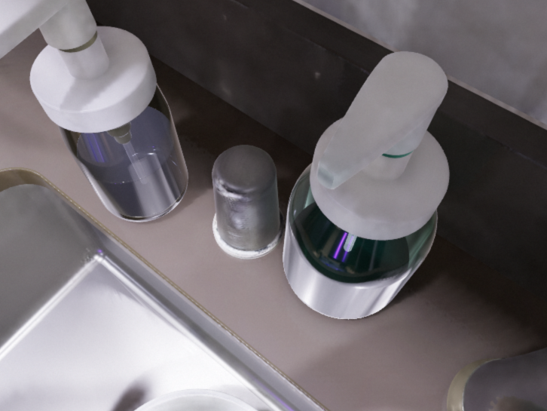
From where this photo was taken, how far away is the surface at (162, 376)? -> Approx. 45.0 cm.
From where this photo was taken, how far away is the surface at (7, 249)? -> Approx. 40.2 cm.
From where this photo was taken, how far away is the surface at (315, 188)? -> Approx. 20.4 cm.
From where this photo was taken, how far away is the surface at (108, 234)? -> Approx. 32.0 cm.
From where this photo was taken, how far away is the surface at (90, 409)? -> Approx. 43.6 cm.
